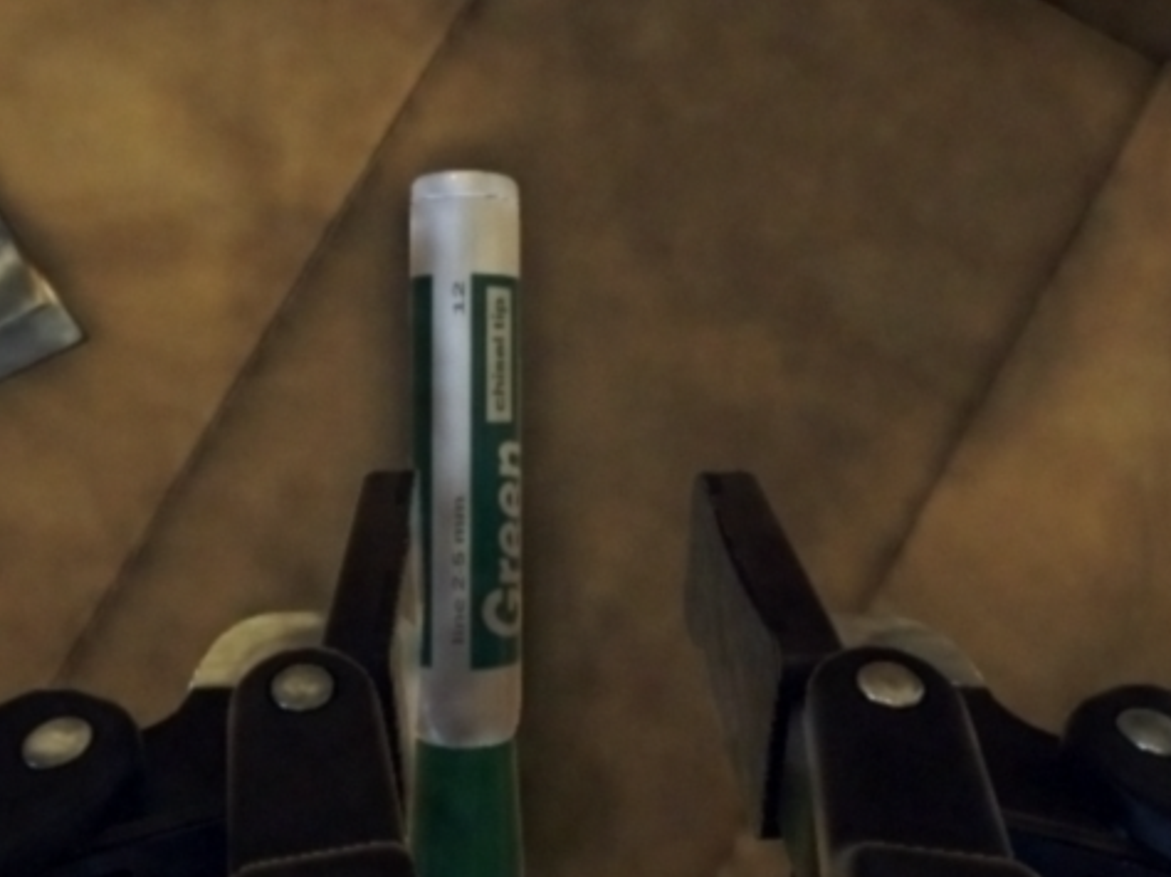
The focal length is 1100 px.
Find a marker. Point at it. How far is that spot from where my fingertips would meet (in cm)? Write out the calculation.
Where the fingertips would meet: at (555, 536), depth ≈ 13.6 cm
Marker: at (485, 529), depth ≈ 17.2 cm
Forward = object depth - fingertip depth = 17.2 - 13.6 = 3.6 cm
Right of the fingertips ≈ -0.8 cm
Down from the fingertips ≈ 0.6 cm
Total distance = √(forward² + right² + down²) = √(3.6² + (-0.8)² + 0.6²) = 3.7 cm
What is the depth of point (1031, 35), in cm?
19.8
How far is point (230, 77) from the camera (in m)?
0.191
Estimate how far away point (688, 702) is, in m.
0.187
